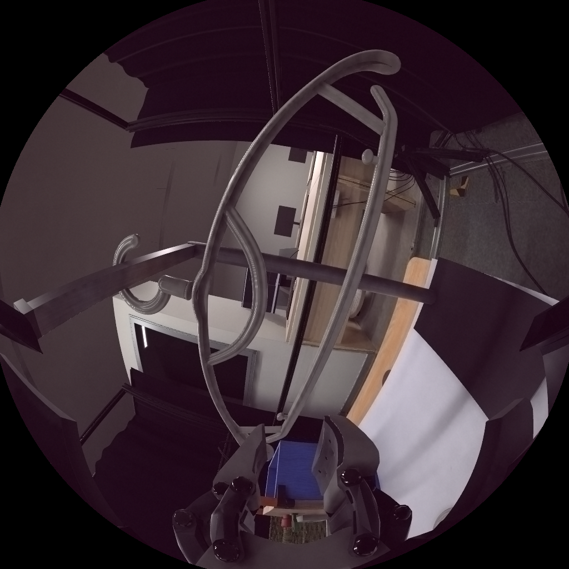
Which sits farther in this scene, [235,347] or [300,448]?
[300,448]

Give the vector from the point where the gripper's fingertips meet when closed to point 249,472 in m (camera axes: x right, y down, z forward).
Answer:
(-0.020, -0.003, -0.042)

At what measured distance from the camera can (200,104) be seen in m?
0.808

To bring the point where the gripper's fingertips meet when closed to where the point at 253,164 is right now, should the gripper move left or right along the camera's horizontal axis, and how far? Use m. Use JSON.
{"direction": "left", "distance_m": 0.022}

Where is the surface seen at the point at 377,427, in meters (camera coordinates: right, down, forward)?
(0.176, 0.271, 0.292)

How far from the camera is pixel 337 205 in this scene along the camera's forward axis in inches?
47.41

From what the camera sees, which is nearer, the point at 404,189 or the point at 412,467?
the point at 412,467

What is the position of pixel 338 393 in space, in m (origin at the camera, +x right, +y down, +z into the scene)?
(0.480, 0.962, 1.579)

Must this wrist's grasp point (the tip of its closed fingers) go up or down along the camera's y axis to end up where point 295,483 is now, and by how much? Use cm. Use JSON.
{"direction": "down", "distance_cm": 22.4}

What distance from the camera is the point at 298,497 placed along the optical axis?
0.187m

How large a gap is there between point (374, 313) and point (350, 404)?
888 millimetres

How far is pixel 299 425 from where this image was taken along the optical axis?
1.411 meters

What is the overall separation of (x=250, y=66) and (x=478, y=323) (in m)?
1.445

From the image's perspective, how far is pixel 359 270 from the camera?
0.123m

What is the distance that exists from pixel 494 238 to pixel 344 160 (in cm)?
104.0

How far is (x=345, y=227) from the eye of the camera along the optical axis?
1285mm

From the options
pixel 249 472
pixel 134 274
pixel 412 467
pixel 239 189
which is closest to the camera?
pixel 249 472

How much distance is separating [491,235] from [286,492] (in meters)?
1.105

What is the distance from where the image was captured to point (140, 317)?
4.815ft

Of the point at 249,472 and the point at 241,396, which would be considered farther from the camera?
the point at 241,396

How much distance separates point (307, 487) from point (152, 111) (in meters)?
1.853

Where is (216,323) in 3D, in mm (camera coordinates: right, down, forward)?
(-532, 304, 1523)

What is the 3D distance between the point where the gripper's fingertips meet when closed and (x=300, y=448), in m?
0.266

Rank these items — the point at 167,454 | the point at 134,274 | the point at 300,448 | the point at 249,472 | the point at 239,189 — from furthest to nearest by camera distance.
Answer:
1. the point at 167,454
2. the point at 300,448
3. the point at 134,274
4. the point at 239,189
5. the point at 249,472

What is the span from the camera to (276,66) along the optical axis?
0.405 meters

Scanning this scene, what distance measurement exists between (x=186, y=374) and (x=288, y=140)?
1.962 metres

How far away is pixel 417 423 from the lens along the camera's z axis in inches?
7.90
